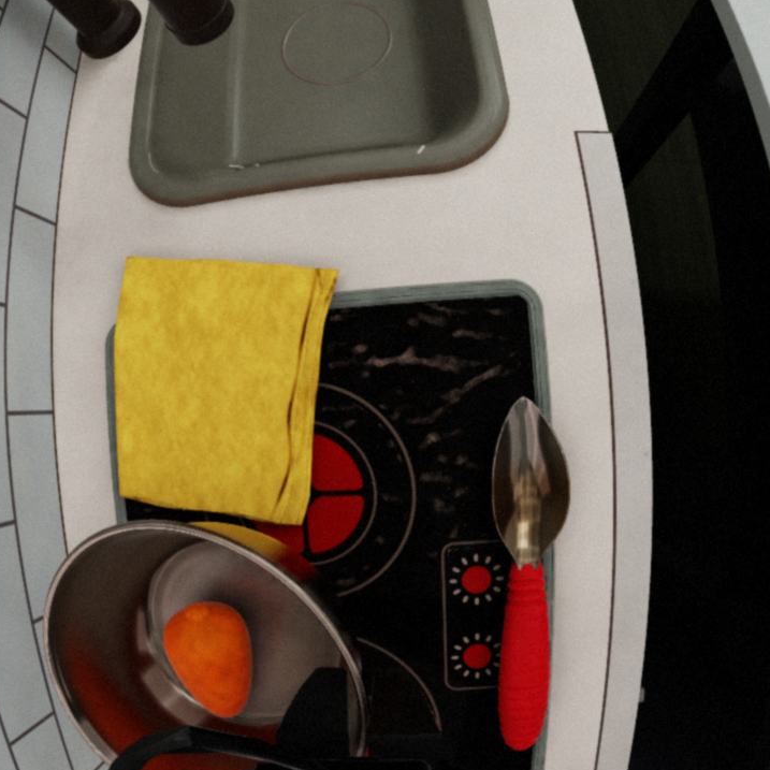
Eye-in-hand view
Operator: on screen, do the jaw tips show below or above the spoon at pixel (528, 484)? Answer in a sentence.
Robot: The jaw tips appear below the spoon at pixel (528, 484) in the photo.
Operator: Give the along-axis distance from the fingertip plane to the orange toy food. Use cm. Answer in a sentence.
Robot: That'd be 1.2 cm.
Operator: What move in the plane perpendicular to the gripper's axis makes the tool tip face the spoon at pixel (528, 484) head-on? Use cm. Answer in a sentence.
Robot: Adjust 6.7 cm right and 6.0 cm up.
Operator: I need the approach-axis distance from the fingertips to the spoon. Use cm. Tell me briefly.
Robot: Something like 5.4 cm.
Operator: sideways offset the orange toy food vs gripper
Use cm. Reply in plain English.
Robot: 5.6 cm left to line up with the orange toy food.
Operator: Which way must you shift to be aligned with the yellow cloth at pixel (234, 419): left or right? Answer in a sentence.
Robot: That's left.
